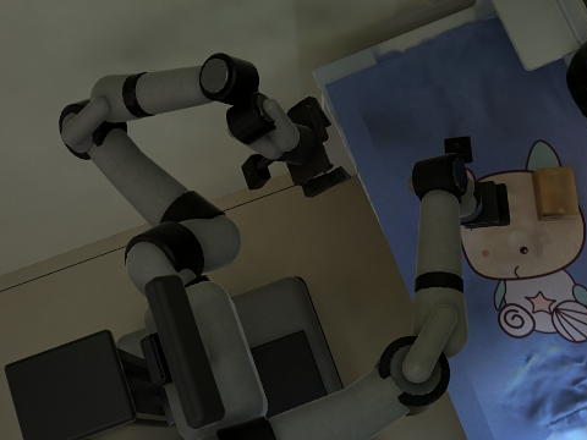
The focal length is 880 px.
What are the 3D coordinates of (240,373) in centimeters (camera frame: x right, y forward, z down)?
(-6.8, 112.7, 19.6)

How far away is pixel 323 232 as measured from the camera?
2.29m

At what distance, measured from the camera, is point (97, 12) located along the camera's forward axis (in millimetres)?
1283

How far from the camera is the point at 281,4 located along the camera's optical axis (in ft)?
4.77

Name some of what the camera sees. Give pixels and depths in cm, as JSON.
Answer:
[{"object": "brown block", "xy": [553, 188], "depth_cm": 151.1}]

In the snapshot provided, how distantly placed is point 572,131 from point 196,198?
70.7 cm

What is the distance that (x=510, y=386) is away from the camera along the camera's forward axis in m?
1.47

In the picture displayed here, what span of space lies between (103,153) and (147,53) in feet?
0.71

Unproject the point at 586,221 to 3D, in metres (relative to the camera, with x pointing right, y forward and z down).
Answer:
(0.513, 1.532, 0.003)

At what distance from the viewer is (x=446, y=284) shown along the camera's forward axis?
3.667 feet

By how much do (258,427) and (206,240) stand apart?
32.1cm

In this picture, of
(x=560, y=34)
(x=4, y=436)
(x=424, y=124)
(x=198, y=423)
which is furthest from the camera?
(x=4, y=436)

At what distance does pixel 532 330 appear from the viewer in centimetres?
149.0

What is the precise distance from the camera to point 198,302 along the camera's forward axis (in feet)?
3.77

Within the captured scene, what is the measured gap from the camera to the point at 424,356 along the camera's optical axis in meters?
1.05

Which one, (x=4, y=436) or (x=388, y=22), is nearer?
(x=388, y=22)

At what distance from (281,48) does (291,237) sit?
30.41 inches

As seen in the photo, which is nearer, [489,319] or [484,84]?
[489,319]
